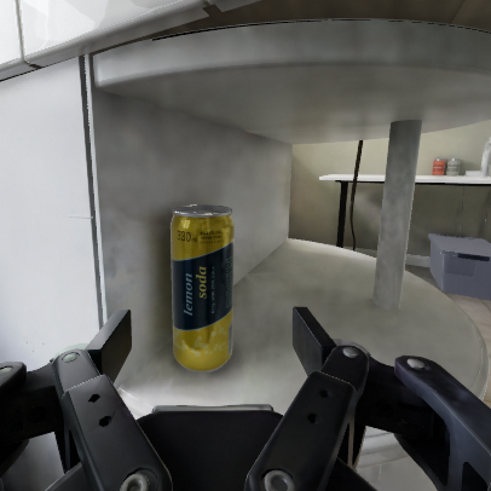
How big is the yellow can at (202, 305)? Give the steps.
Physical span ≈ 15.0 cm
Edges: (202, 204), (202, 373)
Span in pixels = 373 − 204 = 169 px
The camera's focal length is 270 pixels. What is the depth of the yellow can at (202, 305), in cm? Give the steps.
Depth = focal length × physical span / span in pixels = 270 × 15.0 / 169 = 24.0 cm
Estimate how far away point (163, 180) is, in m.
0.257
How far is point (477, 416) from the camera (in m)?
0.067
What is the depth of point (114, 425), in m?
0.061
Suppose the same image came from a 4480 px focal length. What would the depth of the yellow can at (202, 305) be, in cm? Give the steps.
Depth = focal length × physical span / span in pixels = 4480 × 15.0 / 169 = 397.6 cm
